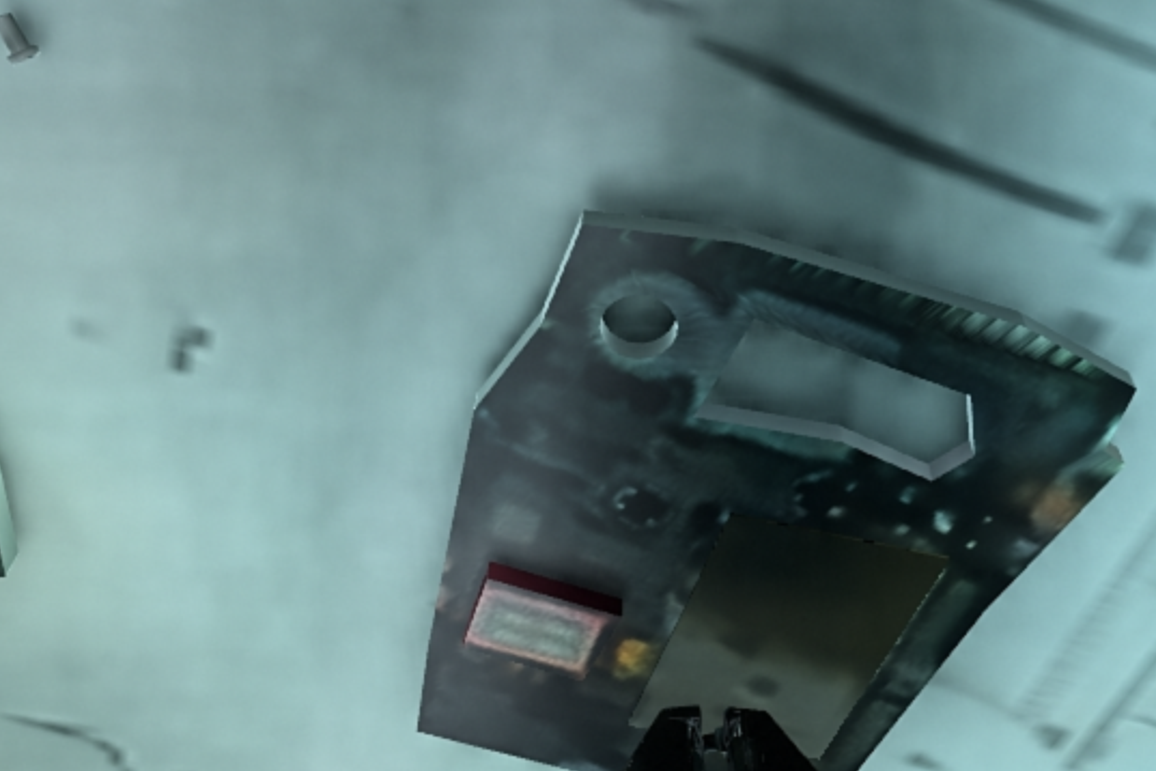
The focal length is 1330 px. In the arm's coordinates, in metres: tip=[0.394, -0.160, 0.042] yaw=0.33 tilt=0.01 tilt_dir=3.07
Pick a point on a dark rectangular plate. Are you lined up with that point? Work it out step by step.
Dark rectangular plate: pixel (829, 582)
Going straight down, the gripper lands at: (709, 628)
Error right in the image ~ 0.012 m
Error up in the image ~ 0.007 m
Image right, in the arm's axes = (cos(yaw), sin(yaw)) = (cos(0.33), sin(0.33)) = (0.946, 0.324)
Image up, in the arm's axes = (-sin(yaw), cos(yaw)) = (-0.324, 0.946)
Move = error right * image right + error up * image up = 0.012 * (0.946, 0.324) + 0.007 * (-0.324, 0.946) = (0.009, 0.011) m
New position = tip + move = (0.394, -0.160) + (0.009, 0.011) = (0.403, -0.149) m
Length of the move = sqrt(0.009**2 + 0.011**2) = 0.014 m
Lined up (within 0.02 m)? 0.014 < 0.02, so yes
